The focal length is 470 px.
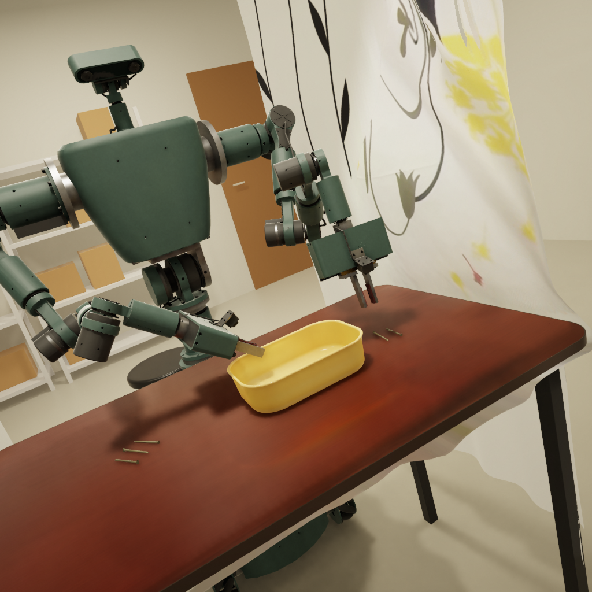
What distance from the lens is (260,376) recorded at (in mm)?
914

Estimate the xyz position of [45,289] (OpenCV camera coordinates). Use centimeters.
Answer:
(-55.3, -1.5, 103.4)

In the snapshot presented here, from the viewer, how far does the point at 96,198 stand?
3.503 ft

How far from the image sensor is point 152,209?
112.1cm

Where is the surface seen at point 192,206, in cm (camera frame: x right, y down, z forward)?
(-25.8, -22.4, 117.1)

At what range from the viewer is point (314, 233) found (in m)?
1.141

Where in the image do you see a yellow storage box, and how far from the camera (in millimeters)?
(289, 356), 938 millimeters

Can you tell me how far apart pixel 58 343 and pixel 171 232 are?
36.5cm

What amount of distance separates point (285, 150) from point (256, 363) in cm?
58.6

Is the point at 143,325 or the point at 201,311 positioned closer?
the point at 143,325

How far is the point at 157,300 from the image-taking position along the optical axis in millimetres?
1217

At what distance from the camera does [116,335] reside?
0.768 m

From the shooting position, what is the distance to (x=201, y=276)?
1260 mm

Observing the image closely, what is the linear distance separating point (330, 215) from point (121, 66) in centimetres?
59.9

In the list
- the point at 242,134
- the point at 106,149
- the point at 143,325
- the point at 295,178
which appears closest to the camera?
the point at 143,325

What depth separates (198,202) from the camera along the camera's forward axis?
1.178 m

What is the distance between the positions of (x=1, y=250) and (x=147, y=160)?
383 mm

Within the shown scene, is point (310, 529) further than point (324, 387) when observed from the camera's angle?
Yes
